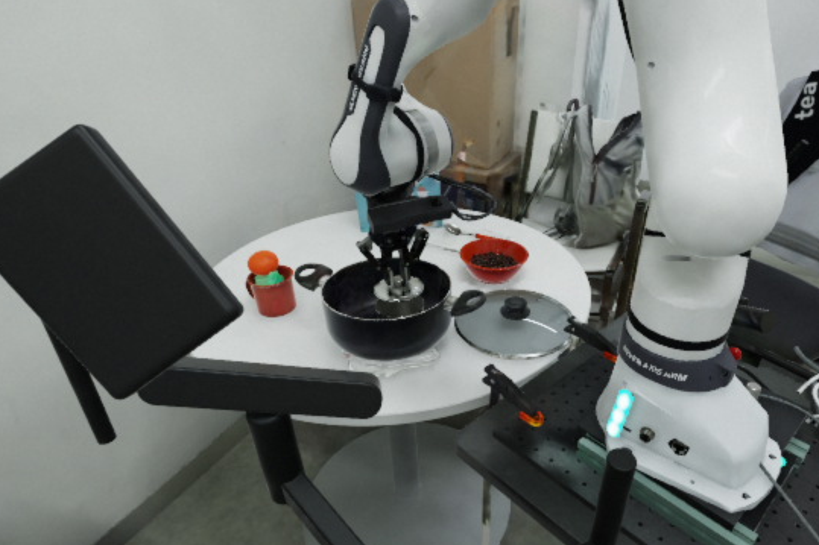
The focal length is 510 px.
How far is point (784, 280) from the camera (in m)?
1.76
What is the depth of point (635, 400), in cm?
59.9
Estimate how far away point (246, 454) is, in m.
1.71
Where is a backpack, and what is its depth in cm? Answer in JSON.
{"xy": [608, 210], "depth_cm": 164.8}
